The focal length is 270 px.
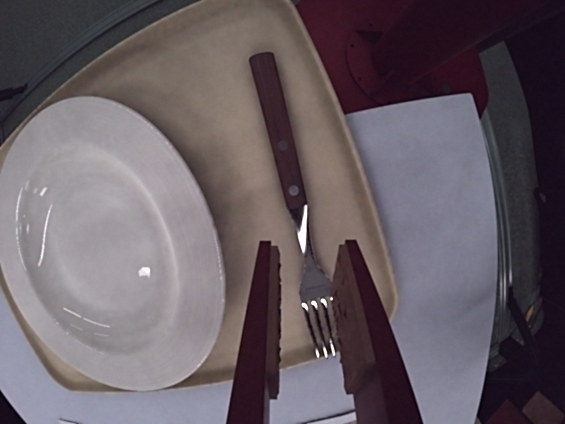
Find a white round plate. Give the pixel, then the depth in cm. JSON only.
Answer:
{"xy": [105, 214], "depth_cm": 15.6}

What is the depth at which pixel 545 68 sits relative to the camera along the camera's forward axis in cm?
57.4

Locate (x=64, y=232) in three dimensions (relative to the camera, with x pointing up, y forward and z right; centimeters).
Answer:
(-1.6, 15.8, -16.9)

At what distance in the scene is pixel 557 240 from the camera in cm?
73.7

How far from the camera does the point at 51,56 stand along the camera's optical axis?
0.72 meters

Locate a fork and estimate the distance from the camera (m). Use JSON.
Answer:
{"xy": [283, 154], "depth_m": 0.151}

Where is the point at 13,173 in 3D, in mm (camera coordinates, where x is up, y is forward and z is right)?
(29, 126, -204)

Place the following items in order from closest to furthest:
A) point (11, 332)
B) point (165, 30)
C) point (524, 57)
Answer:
point (165, 30) → point (11, 332) → point (524, 57)

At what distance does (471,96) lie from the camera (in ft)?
0.51

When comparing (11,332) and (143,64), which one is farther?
(11,332)

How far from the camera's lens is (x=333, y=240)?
0.17m

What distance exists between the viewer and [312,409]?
201mm

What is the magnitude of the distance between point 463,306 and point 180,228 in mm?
230

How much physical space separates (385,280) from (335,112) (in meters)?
0.11

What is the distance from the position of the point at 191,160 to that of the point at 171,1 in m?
0.99

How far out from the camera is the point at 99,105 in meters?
0.12

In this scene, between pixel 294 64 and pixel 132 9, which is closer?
pixel 294 64

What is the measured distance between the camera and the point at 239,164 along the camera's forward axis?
162mm
